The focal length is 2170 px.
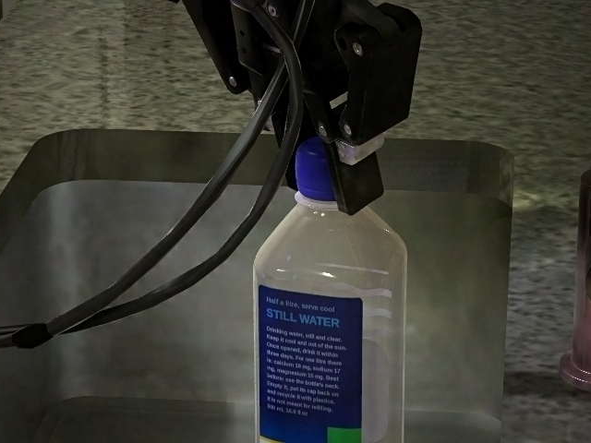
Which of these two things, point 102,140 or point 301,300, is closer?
point 301,300

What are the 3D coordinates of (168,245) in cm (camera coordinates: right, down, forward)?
(-4.3, 0.8, 74.0)

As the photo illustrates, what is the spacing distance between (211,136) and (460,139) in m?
0.171

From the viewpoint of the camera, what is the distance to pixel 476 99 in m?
1.553

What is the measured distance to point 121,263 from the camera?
5.062 feet

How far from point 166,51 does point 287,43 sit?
3.065 feet

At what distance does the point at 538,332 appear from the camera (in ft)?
3.877

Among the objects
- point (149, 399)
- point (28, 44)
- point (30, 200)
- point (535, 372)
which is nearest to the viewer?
point (535, 372)

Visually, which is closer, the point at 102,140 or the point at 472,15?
the point at 102,140

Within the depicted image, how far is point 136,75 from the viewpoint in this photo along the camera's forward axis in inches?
63.36

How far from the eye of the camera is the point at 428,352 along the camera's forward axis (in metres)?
1.543

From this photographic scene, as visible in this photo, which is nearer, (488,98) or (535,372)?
(535,372)

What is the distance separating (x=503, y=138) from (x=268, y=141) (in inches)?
6.34

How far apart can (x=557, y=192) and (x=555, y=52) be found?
30.1cm

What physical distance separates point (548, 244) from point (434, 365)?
0.878 feet

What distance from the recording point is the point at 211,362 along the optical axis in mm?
1565

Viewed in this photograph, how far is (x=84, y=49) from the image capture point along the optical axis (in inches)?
65.75

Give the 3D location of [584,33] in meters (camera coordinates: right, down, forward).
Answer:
(0.227, -0.148, 1.702)

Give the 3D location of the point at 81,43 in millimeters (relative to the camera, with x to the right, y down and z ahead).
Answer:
(-166, -138, 1684)

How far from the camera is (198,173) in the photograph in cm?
150.2

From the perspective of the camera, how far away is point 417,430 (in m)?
1.541

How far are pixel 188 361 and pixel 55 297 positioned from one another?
0.350 feet

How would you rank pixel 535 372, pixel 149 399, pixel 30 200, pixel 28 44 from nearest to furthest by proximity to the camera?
pixel 535 372 → pixel 30 200 → pixel 149 399 → pixel 28 44
